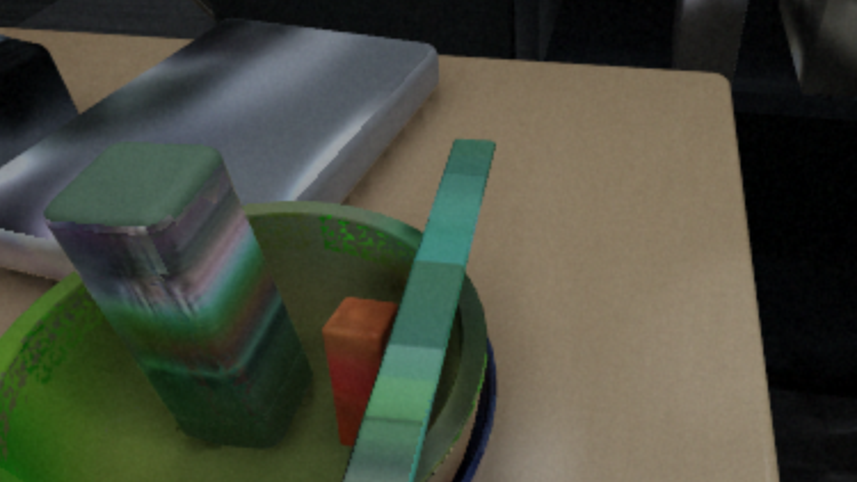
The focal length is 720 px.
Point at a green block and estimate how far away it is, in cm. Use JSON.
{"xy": [186, 263], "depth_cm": 19.0}
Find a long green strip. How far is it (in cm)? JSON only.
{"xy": [435, 268], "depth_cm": 22.7}
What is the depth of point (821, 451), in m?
1.256
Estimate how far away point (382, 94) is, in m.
0.389
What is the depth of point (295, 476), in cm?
23.2
